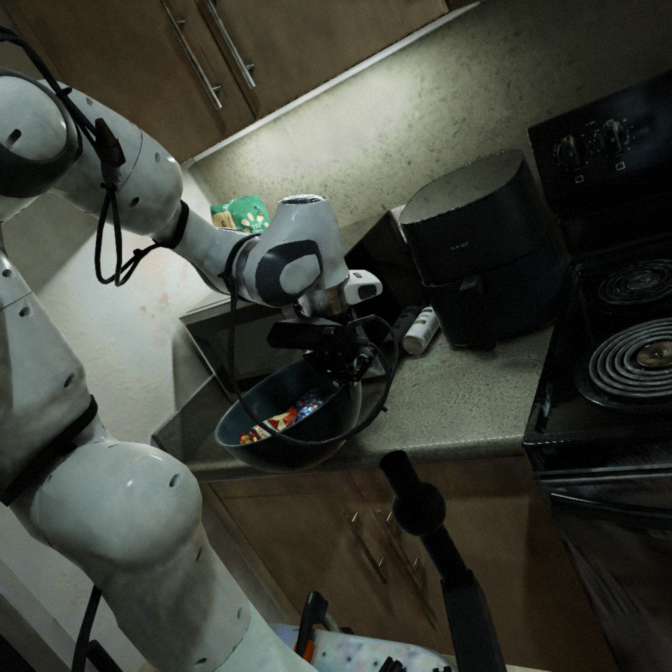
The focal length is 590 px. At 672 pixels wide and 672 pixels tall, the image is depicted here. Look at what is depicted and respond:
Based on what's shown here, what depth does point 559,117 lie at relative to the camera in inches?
43.09

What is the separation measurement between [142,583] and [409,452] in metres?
0.58

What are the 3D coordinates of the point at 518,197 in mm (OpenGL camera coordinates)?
(333, 252, -1075)

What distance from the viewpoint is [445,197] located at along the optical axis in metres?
1.17

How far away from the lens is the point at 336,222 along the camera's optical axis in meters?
0.85

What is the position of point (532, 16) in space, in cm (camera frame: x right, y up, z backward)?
(37.3, 60.5, -111.7)

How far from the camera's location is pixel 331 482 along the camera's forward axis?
1185 mm

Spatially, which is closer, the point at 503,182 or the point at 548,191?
the point at 503,182

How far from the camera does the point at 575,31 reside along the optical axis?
1.10 metres

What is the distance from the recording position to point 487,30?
3.807 feet

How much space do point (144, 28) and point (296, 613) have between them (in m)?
1.40

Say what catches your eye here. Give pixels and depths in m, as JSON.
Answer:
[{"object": "white can", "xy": [420, 338], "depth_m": 1.279}, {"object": "black appliance", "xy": [439, 222], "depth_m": 1.105}]

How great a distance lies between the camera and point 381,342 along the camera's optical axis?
1.25 metres

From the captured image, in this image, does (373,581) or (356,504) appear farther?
(373,581)

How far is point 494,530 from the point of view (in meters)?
1.06

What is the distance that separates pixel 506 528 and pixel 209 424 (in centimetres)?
75.6

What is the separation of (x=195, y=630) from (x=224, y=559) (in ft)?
3.10

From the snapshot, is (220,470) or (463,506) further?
(220,470)
